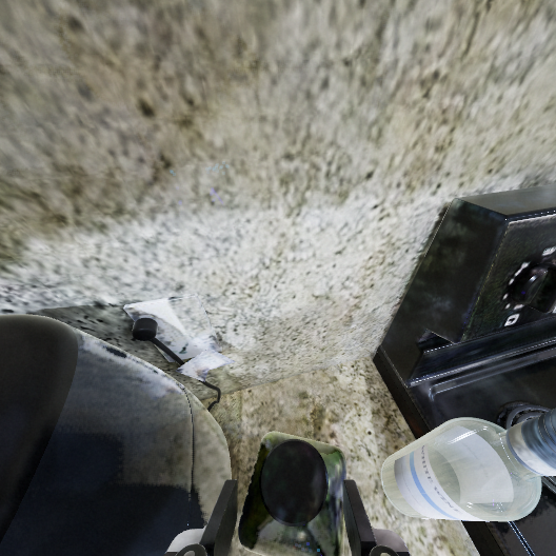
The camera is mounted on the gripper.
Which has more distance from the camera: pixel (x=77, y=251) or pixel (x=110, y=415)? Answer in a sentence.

Between pixel (x=77, y=251) and pixel (x=110, y=415), the one that lies farther from the camera is pixel (x=77, y=251).

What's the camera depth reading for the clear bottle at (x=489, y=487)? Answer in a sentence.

The clear bottle at (x=489, y=487) appears at a camera distance of 0.137 m.

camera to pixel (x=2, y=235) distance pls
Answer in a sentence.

The picture puts pixel (x=2, y=235) at a depth of 0.184 m.

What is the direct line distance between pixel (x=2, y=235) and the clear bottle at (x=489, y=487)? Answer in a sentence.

The distance separating pixel (x=2, y=235) and the clear bottle at (x=489, y=487) is roughly 0.395 m.

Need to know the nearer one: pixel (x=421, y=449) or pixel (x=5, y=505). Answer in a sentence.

In the depth comparison of pixel (x=421, y=449) and pixel (x=5, y=505), the closer one is pixel (x=5, y=505).

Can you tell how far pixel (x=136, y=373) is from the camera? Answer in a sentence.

The range from the camera to pixel (x=136, y=373) is 0.188 m.

